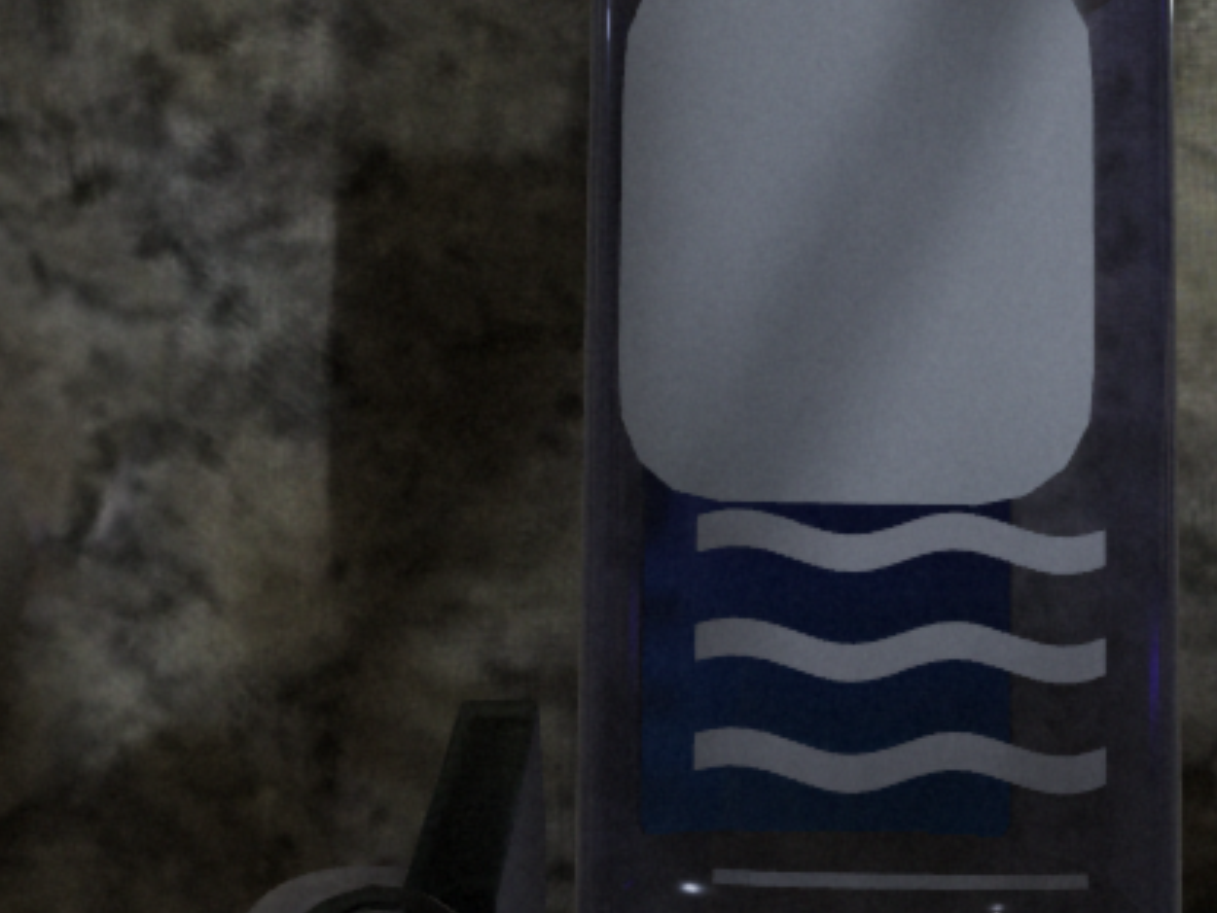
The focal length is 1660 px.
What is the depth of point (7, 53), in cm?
22.0
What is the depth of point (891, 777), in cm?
15.2
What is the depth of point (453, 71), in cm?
22.0
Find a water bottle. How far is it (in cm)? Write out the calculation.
Position in the image: (795, 745)
Edge pixels: (583, 450), (1178, 450)
Span in pixels = 1178 − 583 = 595 px
Actual span ≈ 5.8 cm
Distance from the camera = focal length × actual span / span in pixels = 1660 × 5.8 / 595 = 16.2 cm
